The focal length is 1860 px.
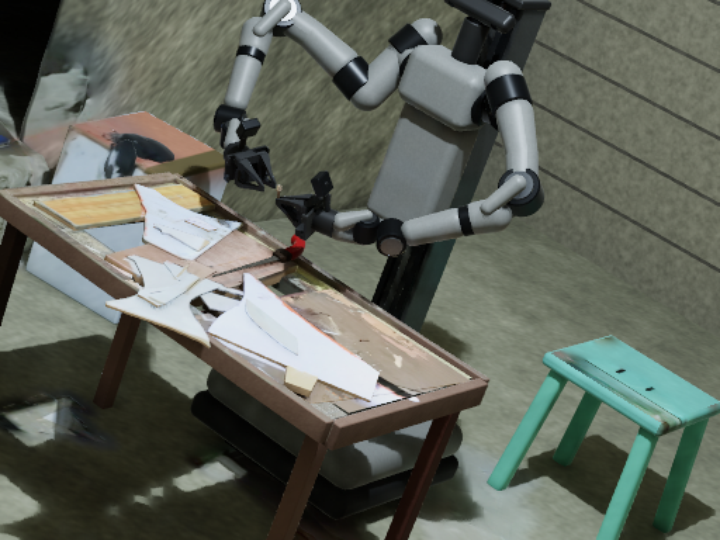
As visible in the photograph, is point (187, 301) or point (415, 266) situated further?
point (415, 266)

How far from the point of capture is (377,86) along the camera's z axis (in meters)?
4.130

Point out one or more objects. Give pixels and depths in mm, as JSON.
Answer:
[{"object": "orange wood grain plank", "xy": [110, 204], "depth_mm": 3928}, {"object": "green stool", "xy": [657, 393], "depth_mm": 4559}, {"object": "red-handled hand saw", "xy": [293, 255], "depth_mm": 3969}]

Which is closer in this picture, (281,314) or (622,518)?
(281,314)

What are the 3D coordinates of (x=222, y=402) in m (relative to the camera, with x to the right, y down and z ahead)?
(-0.320, 0.310, 4.336)

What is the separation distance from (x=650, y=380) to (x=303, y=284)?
3.655ft

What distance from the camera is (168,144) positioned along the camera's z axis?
4.848 metres

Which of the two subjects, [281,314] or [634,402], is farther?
[634,402]

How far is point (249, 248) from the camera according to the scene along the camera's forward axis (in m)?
3.970

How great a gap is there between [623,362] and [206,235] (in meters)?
1.268

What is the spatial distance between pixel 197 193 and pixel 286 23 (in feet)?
1.407

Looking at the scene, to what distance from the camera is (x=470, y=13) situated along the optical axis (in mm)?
4007

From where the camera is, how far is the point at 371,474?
418.1 cm

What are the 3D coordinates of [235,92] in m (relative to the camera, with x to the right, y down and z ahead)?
(-0.274, -0.391, 4.080)

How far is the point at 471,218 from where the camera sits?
378.7 centimetres

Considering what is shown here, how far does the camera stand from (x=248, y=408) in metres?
4.273

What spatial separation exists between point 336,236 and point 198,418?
28.97 inches

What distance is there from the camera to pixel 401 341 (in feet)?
12.540
